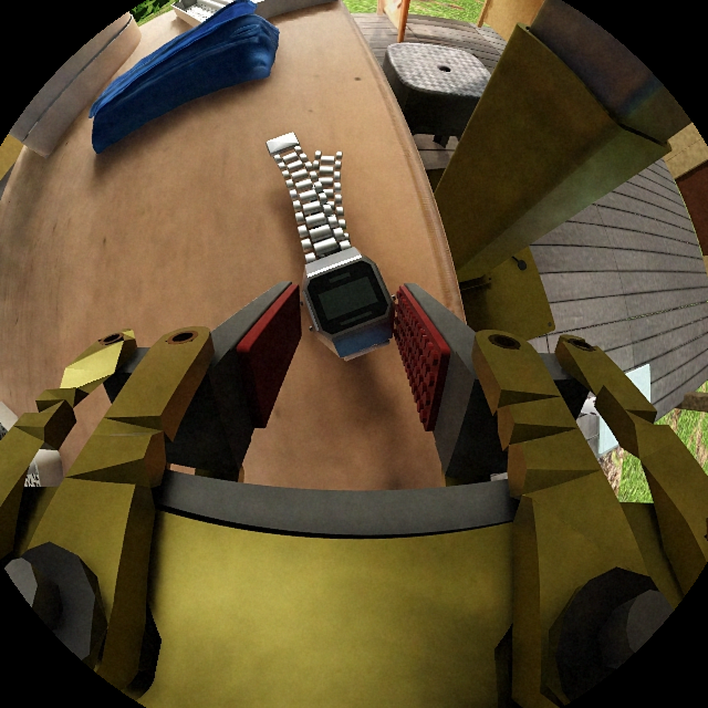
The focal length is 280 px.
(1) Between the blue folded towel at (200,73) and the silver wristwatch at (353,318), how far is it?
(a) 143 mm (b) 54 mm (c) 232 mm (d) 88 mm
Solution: (c) 232 mm
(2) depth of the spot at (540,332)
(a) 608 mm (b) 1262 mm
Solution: (a) 608 mm
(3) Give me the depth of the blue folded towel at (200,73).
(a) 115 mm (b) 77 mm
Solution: (a) 115 mm
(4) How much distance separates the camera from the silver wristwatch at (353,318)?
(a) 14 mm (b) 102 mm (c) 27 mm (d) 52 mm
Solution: (b) 102 mm
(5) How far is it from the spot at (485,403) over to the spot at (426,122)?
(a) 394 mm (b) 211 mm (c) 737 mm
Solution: (c) 737 mm
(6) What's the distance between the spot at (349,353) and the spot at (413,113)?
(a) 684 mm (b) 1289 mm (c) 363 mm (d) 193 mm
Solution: (a) 684 mm
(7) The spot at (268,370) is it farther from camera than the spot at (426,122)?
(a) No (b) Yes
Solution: (a) No
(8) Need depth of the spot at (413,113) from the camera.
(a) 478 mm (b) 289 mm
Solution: (a) 478 mm
